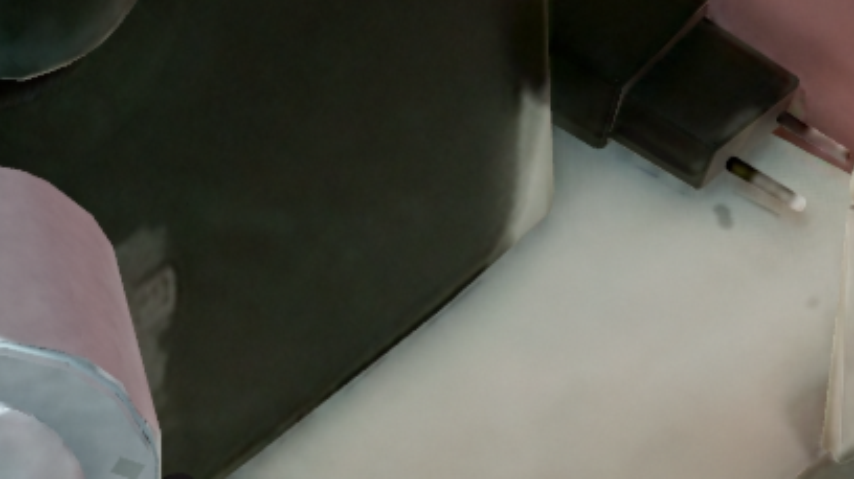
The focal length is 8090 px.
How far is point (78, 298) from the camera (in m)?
1.16
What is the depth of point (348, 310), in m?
1.53
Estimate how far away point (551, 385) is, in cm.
154.4
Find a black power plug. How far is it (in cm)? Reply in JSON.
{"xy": [645, 19], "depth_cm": 158.8}
